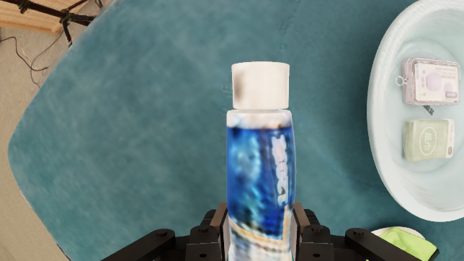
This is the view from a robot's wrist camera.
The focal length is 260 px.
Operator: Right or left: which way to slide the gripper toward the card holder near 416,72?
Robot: Hmm, right.
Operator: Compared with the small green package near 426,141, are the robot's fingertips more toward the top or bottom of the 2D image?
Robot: The robot's fingertips are nearer the bottom of the 2D image than the small green package near 426,141.
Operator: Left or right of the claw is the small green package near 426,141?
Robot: The small green package near 426,141? right.
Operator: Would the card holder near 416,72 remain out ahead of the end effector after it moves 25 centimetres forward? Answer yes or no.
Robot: No.
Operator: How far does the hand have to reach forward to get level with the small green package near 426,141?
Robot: Approx. 14.0 centimetres.
